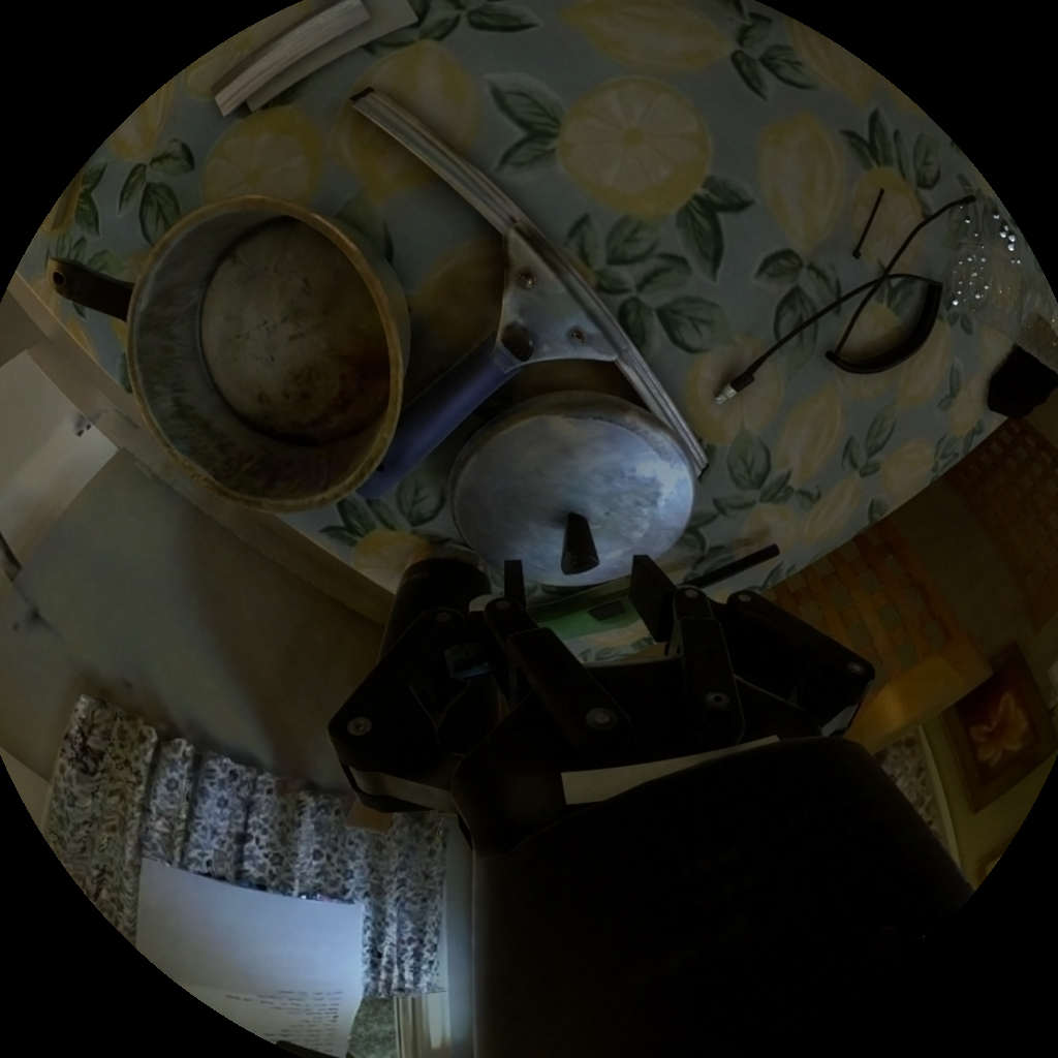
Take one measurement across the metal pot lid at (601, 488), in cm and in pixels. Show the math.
Physical span: about 14.8 cm
Opposite edges: (448, 488), (697, 488)
Span in pixels = 697 - 448 = 249 px
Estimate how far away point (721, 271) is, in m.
0.165
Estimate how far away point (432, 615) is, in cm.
11.5
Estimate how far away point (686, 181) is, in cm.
13.2
